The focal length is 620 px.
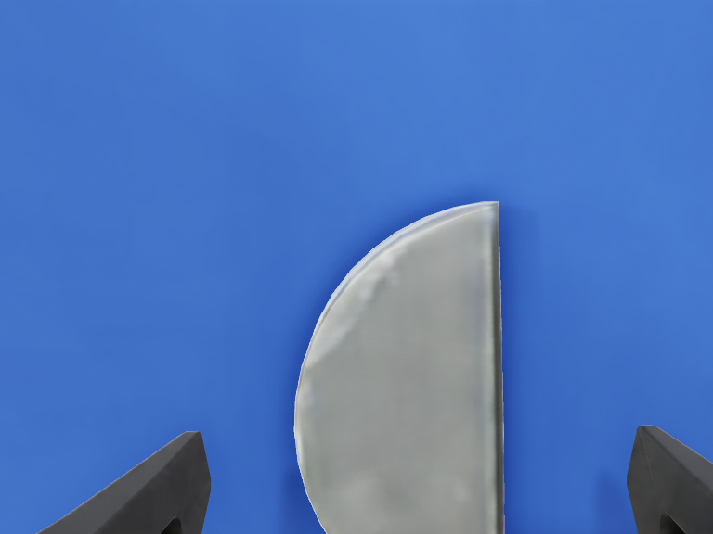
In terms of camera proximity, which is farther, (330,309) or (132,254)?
(132,254)

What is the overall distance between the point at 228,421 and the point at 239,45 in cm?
9.7

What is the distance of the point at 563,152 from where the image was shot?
0.521 ft

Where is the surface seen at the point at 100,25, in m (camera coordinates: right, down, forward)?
(-0.064, -0.061, 0.161)

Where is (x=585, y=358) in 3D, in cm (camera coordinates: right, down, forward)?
(6.1, 2.4, 16.2)

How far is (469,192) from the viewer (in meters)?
0.160

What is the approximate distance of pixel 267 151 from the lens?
0.530ft

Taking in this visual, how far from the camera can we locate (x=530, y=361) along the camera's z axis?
16.2 centimetres

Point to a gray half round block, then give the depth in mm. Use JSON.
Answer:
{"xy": [417, 369], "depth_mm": 142}

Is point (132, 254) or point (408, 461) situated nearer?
point (408, 461)

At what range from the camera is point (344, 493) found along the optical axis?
0.478 ft

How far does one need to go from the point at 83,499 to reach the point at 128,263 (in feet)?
0.209

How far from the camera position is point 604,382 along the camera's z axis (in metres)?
0.162

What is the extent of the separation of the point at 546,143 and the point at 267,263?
7.9cm

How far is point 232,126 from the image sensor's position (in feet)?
0.530

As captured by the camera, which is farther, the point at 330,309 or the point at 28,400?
the point at 28,400

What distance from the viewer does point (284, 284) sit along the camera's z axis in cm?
16.4

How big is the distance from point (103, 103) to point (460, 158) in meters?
0.092
